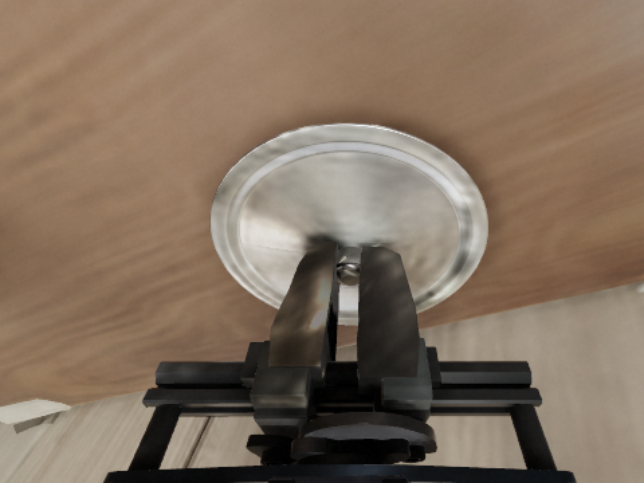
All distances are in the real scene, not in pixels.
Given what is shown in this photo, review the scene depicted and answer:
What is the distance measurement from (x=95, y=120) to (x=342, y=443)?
10.6cm

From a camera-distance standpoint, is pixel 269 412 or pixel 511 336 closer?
pixel 269 412

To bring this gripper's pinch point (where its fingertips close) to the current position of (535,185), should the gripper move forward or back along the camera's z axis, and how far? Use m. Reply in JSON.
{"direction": "back", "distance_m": 0.021}

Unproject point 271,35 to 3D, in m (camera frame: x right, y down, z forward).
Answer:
(-0.011, -0.048, 0.077)

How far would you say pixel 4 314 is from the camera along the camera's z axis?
178mm

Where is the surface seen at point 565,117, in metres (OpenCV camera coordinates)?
(0.067, -0.034, 0.079)

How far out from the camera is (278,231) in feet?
0.374

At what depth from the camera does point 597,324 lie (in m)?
0.120

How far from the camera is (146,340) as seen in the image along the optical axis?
0.612ft

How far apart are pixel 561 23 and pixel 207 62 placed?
8.4cm

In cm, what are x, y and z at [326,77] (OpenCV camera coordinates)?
(0.2, -4.1, 8.1)

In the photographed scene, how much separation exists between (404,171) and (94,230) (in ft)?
0.372

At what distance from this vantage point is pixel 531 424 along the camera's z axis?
0.070 metres

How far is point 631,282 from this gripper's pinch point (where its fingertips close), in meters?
0.123

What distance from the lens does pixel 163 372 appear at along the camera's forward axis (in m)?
0.091

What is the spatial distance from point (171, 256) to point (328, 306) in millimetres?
78

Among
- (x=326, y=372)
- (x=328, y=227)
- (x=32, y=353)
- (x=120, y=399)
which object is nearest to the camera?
(x=326, y=372)

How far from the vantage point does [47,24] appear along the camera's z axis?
0.271 feet

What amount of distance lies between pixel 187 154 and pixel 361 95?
5.5 cm

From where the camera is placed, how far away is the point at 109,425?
23.3cm

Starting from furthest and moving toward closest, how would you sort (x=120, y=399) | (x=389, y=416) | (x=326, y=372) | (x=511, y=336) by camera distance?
(x=120, y=399)
(x=511, y=336)
(x=326, y=372)
(x=389, y=416)

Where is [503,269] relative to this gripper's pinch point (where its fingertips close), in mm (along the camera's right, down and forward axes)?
(64, 2, 7)

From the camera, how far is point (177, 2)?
7.5 centimetres

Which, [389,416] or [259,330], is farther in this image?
[259,330]

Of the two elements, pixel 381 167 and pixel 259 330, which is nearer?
pixel 381 167

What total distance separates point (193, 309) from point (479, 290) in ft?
0.434

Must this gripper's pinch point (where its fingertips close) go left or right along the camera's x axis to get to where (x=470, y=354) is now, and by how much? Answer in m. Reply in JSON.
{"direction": "right", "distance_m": 0.058}
